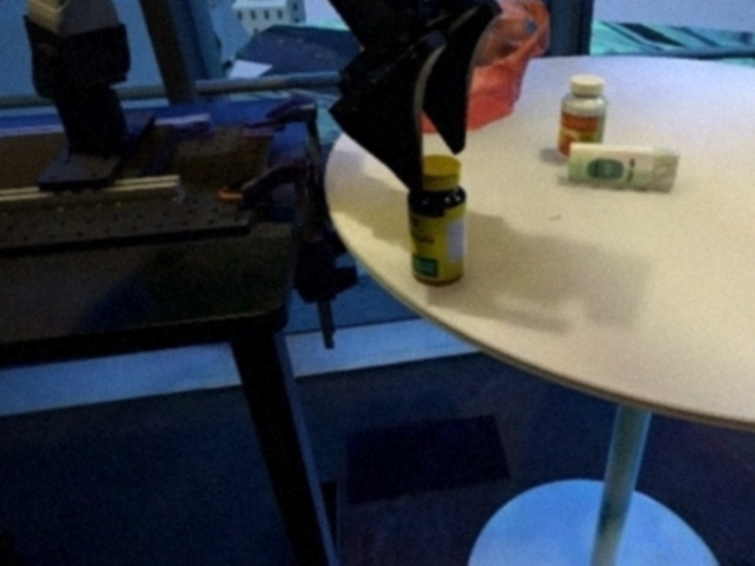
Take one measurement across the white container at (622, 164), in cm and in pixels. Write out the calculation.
Real size ≈ 9.3 cm
Opposite edges: (568, 161), (653, 167)
Size in pixels = √((653 − 568)² + (167 − 161)²) = 85 px
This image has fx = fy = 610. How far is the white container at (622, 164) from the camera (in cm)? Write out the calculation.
Depth = focal length × real size ÷ size in pixels = 610 × 9.3 ÷ 85 = 66.7 cm
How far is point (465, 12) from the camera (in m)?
0.43
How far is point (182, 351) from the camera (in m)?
2.09
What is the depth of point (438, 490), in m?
1.62
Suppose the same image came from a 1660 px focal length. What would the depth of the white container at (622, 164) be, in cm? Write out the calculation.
Depth = focal length × real size ÷ size in pixels = 1660 × 9.3 ÷ 85 = 181.6 cm
